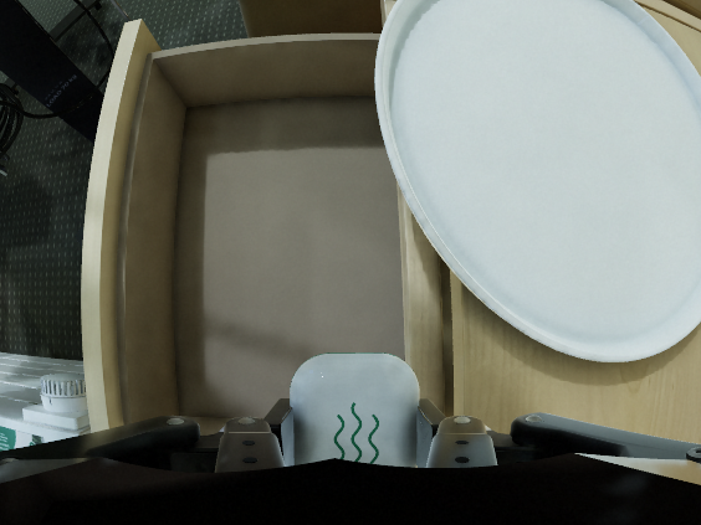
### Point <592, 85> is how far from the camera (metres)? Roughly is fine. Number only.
0.18

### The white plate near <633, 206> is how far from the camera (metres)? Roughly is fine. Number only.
0.18

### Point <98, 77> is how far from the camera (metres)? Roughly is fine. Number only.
0.94

